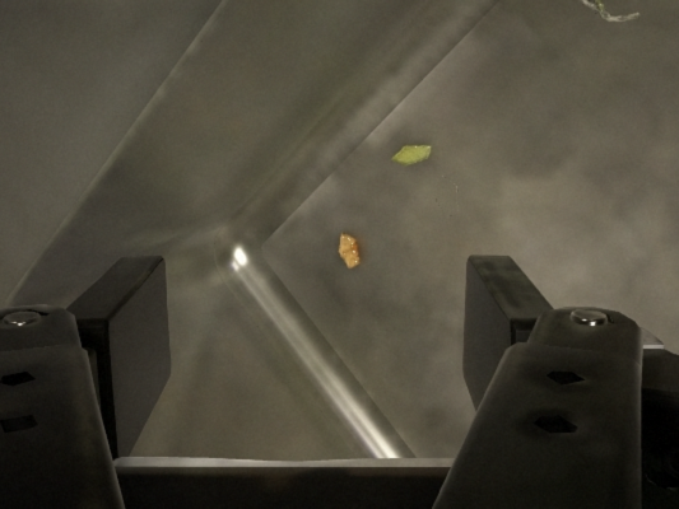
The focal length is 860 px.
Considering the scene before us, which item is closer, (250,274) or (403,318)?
(403,318)

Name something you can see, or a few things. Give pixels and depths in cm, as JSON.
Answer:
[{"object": "food crumb", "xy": [347, 255], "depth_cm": 46.4}, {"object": "leaf food scrap", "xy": [414, 153], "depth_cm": 42.9}]

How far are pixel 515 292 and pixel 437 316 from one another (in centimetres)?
33.4

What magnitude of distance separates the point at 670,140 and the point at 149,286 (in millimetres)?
300

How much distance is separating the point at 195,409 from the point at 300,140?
5.71 inches

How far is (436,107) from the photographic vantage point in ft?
1.374

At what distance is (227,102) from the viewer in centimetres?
33.5

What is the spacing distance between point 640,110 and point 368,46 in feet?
0.400

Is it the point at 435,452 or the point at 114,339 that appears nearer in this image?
the point at 114,339

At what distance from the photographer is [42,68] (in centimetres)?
31.7

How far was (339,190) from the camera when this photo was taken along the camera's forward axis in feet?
1.507

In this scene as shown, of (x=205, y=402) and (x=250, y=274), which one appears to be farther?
(x=250, y=274)

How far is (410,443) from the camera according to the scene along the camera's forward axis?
47.8 cm

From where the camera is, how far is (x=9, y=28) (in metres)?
0.321

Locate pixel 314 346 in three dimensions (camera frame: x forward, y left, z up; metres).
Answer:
(0.493, 0.015, -0.053)

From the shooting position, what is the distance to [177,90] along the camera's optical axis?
29.8cm

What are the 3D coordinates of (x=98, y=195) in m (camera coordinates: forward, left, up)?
(0.330, 0.092, 0.023)

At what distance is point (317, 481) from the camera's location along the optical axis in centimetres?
6.6
